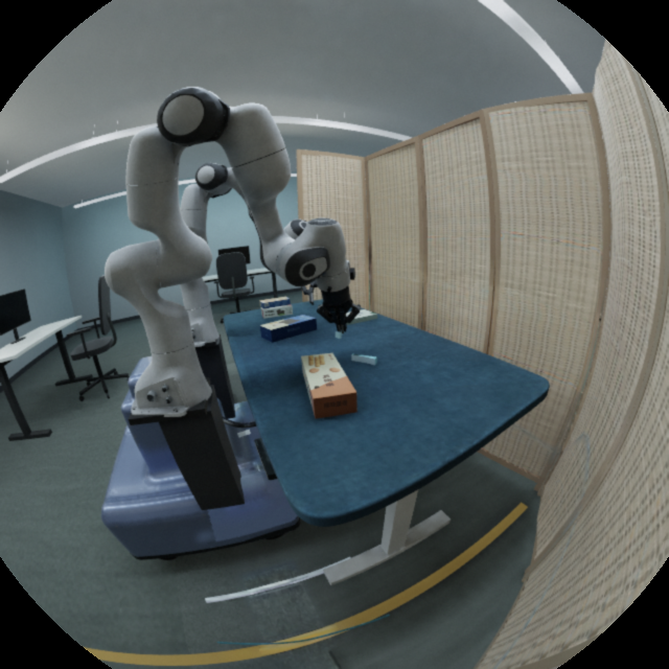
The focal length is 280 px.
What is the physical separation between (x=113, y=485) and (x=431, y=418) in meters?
1.082

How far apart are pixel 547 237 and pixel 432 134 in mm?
812

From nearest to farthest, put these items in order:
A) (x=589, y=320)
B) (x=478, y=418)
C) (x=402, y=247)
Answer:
(x=478, y=418) < (x=589, y=320) < (x=402, y=247)

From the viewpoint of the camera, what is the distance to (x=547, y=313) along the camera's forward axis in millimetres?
854

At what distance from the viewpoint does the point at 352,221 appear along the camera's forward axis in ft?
5.723

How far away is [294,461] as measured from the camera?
43.1cm

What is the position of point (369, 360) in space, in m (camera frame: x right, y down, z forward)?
(0.101, 0.074, 0.788)

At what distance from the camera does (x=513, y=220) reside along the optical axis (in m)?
0.875

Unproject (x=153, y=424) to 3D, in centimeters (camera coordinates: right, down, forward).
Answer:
(-57.7, 28.8, 71.7)

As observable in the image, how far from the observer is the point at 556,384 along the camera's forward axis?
33.97 inches

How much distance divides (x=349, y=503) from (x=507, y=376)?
553 millimetres

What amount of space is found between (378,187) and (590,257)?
4.397ft

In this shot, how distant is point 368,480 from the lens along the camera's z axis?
1.257 ft

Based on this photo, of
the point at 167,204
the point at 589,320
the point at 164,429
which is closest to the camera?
the point at 167,204

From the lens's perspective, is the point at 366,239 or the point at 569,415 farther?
the point at 366,239

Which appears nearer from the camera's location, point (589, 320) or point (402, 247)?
point (589, 320)

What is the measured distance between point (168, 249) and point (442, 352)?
0.803 metres

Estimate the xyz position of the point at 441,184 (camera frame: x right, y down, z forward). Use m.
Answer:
(0.541, -0.758, 1.185)

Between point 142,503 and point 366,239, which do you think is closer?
point 142,503

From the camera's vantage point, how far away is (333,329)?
3.687 feet

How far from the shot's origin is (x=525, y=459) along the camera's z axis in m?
1.016

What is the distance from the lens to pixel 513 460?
1071 millimetres

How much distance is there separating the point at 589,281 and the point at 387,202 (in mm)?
1266
